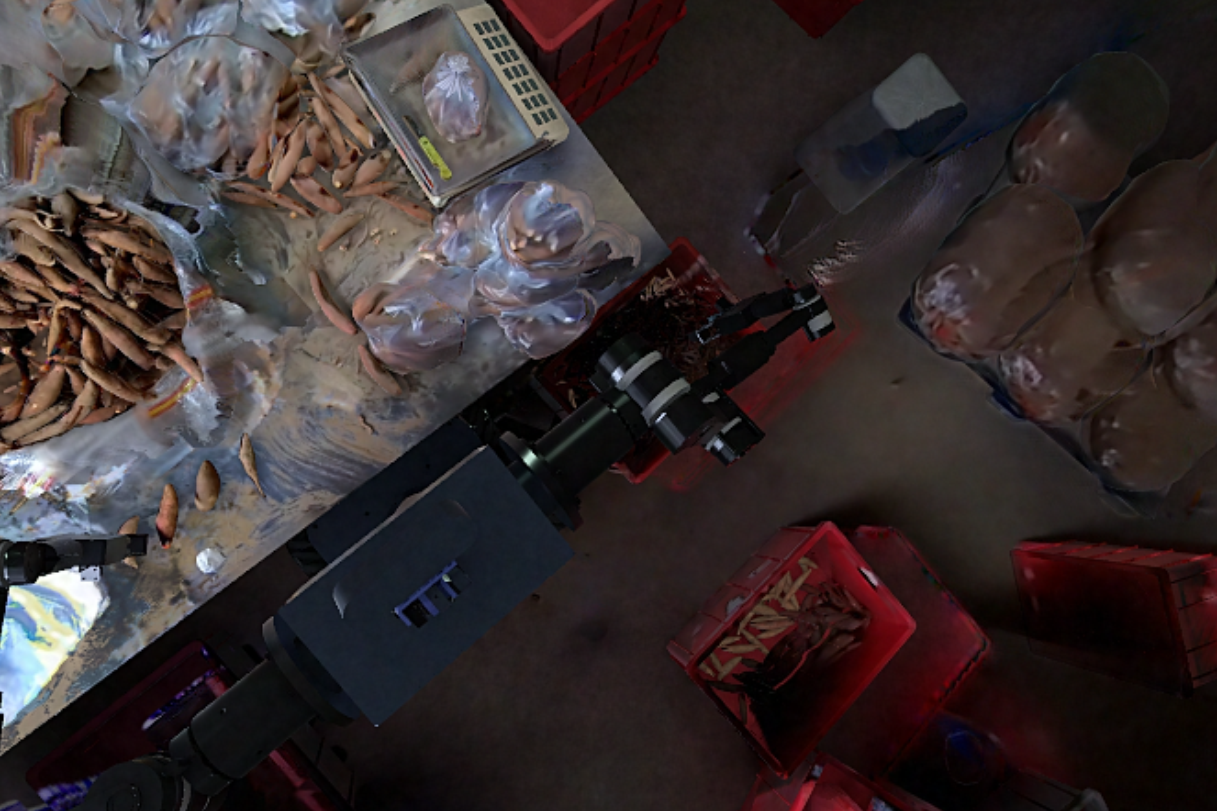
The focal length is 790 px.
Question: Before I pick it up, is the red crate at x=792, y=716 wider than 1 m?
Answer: no

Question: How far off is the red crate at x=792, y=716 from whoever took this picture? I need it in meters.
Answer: 2.4

